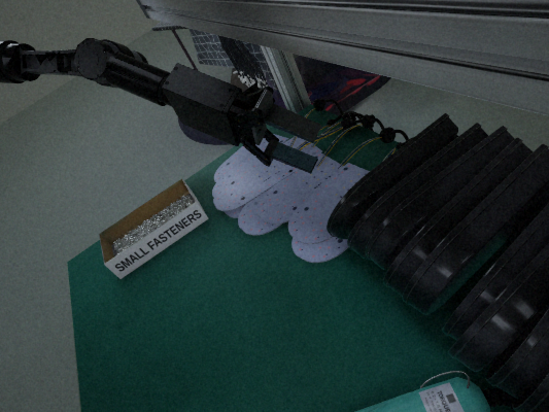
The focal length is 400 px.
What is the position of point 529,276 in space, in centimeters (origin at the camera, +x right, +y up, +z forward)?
(18.4, -5.1, 28.7)

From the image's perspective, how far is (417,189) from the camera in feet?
1.336

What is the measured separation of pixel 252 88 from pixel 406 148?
0.217 m

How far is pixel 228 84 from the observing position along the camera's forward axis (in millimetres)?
494

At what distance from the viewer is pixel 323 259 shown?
1.711 feet

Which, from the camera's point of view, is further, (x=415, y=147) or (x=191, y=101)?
(x=191, y=101)

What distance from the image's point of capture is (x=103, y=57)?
55.9 cm

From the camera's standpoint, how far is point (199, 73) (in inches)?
19.74

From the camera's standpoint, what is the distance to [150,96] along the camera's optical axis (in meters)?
0.539

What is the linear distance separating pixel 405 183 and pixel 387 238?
0.061 m

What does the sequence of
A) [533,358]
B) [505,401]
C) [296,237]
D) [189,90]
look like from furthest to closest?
[296,237]
[189,90]
[505,401]
[533,358]

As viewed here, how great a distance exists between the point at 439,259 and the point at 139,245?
48.6 cm

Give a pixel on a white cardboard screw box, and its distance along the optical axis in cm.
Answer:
(150, 249), 67.3 cm

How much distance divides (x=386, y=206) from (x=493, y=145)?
12.1cm

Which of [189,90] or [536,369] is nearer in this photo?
[536,369]

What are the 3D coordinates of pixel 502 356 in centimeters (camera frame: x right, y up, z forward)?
(20.2, -13.4, 35.3)

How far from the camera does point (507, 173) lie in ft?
1.222

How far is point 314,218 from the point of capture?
578mm
